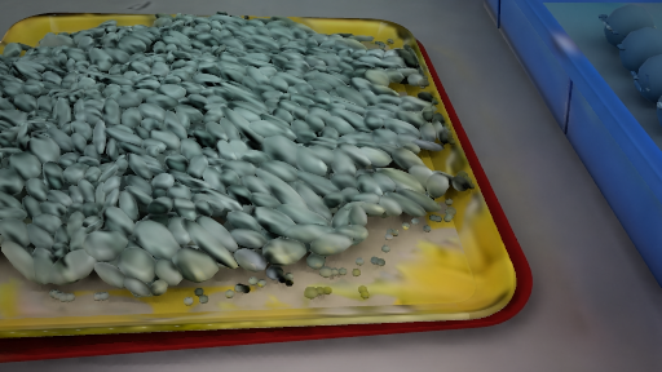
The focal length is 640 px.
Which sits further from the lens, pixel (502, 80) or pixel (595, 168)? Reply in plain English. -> The more distant is pixel (502, 80).
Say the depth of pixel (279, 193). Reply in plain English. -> 27.5 cm from the camera.
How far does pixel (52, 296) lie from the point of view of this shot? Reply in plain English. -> Around 23.2 cm.
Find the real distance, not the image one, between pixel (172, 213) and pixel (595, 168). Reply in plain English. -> Around 20.1 cm, point to point.
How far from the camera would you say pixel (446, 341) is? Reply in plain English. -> Its depth is about 23.9 cm.
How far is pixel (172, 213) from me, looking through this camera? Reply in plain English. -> Estimated at 25.7 cm.
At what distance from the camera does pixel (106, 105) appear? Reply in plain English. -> Somewhere near 29.5 cm.
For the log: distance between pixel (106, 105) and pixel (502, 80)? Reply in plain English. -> It's about 23.0 cm.
